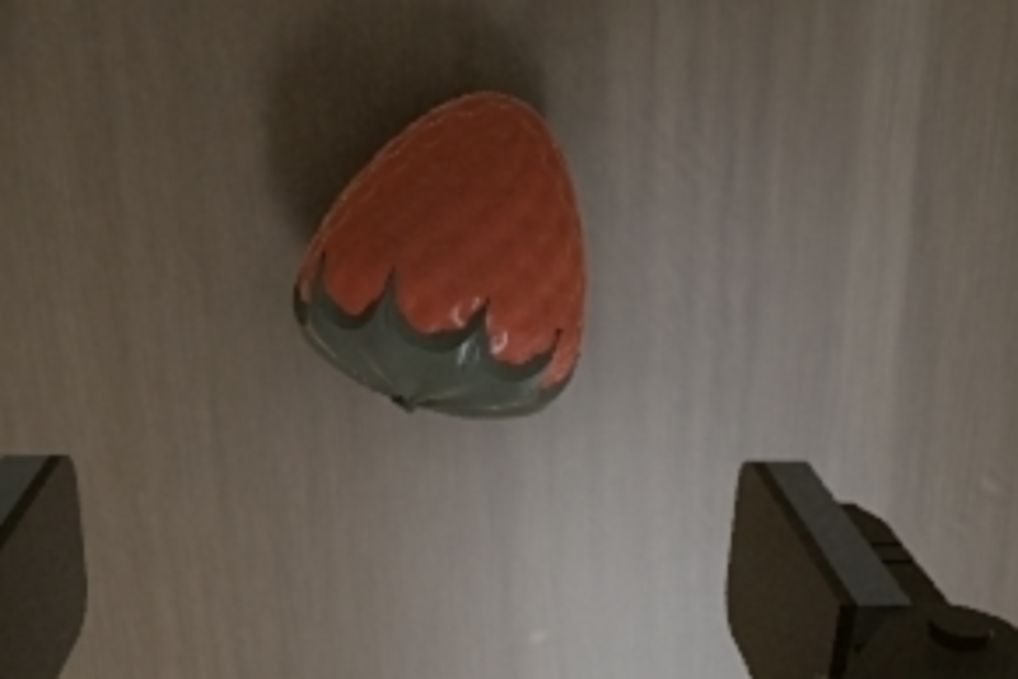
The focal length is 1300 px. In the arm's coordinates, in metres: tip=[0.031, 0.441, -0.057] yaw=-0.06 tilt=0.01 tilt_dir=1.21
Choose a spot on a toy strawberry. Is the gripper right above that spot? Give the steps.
Toy strawberry: pixel (488, 334)
Where the gripper would land: (410, 402)
Gap right in the image ≈ 0.010 m
Gap up in the image ≈ 0.014 m
Image right, in the arm's axes = (cos(yaw), sin(yaw)) = (cos(-0.06), sin(-0.06)) = (0.998, -0.060)
Image up, in the arm's axes = (-sin(yaw), cos(yaw)) = (0.060, 0.998)
Move = gap right · image right + gap up · image up = 0.010 · (0.998, -0.060) + 0.014 · (0.060, 0.998) = (0.011, 0.013) m
Goal = tip + move = (0.031, 0.441) + (0.011, 0.013) = (0.042, 0.454) m
Length of the move = √(0.011² + 0.013²) = 0.017 m
Lined up (within 0.02 m)? 0.017 < 0.02, so yes
